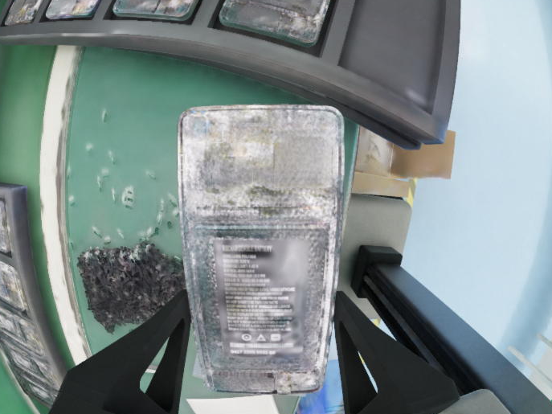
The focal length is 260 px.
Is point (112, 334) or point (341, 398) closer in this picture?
point (112, 334)

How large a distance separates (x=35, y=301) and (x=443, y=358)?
66.5cm

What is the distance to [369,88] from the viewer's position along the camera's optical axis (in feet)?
0.534

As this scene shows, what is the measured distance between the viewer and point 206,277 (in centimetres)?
11.6

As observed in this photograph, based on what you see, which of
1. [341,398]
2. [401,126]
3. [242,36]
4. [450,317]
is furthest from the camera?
[341,398]

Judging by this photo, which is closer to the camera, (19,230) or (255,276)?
(255,276)

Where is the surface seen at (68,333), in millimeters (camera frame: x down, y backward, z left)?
(188, -259, 303)

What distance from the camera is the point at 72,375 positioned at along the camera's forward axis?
4.9 centimetres

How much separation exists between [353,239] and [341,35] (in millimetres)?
716

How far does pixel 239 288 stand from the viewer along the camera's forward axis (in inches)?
4.62

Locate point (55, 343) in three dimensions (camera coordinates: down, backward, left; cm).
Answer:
(23.3, -27.4, 36.8)

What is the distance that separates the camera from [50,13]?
12.6 centimetres

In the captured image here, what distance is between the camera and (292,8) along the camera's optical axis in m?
0.148

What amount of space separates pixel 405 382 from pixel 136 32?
249mm

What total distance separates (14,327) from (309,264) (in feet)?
1.682

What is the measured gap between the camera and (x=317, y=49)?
16.2 centimetres

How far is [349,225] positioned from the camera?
79.3cm
